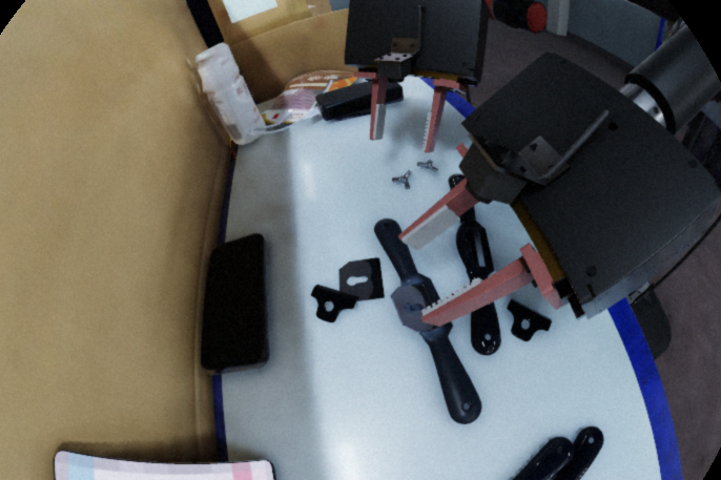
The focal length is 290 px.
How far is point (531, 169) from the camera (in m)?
0.116
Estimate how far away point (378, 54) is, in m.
0.232
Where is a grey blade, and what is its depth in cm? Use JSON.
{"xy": [367, 288], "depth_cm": 26.3}
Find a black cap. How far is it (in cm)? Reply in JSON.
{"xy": [539, 318], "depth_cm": 20.7}
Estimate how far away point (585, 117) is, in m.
0.095
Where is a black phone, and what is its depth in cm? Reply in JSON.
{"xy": [234, 288], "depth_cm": 28.3}
